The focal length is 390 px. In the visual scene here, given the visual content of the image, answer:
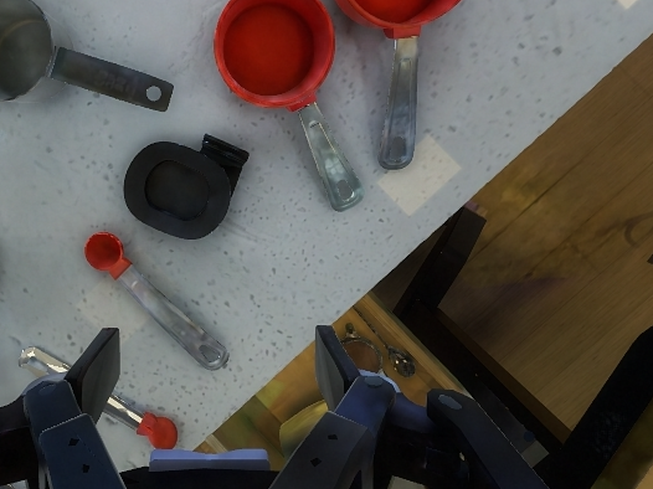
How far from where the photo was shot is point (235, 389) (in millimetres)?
265

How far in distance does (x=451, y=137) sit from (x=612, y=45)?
10.4cm

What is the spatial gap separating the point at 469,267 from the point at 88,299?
118.0 cm

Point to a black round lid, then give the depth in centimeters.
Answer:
[194,207], 22.1 centimeters

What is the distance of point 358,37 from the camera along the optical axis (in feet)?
0.730

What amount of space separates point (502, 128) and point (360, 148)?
83 mm

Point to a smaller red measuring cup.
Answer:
(289,55)

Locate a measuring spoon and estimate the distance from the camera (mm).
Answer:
(99, 251), 225 mm

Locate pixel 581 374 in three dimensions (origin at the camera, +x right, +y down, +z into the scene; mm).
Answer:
(670, 312, 1420)

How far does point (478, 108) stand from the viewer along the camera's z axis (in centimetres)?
24.6

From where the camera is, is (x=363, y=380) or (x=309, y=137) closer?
(x=363, y=380)

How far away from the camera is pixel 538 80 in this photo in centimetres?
24.7

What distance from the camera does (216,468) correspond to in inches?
3.92

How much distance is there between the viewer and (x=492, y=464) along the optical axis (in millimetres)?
107

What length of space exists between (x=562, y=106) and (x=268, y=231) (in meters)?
0.188

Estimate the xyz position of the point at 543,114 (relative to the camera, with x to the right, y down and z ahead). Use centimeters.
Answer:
(12.1, -8.3, 25.3)

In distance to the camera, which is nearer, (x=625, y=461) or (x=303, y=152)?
(x=303, y=152)

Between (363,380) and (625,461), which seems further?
(625,461)

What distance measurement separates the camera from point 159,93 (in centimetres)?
21.0

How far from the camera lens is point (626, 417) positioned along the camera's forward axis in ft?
1.908
